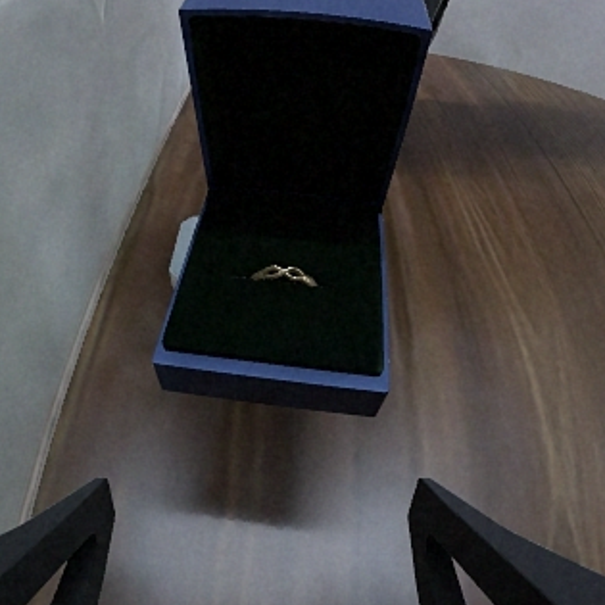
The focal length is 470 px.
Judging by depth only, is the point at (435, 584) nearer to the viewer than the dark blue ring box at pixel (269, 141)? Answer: yes
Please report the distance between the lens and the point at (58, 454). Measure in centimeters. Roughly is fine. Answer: 17 centimeters
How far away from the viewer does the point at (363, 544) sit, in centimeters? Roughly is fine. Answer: 16 centimeters
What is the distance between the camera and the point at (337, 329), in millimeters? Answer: 113 millimeters
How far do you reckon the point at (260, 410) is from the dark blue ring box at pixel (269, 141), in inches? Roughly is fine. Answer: 4 inches
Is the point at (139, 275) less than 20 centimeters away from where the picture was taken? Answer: no
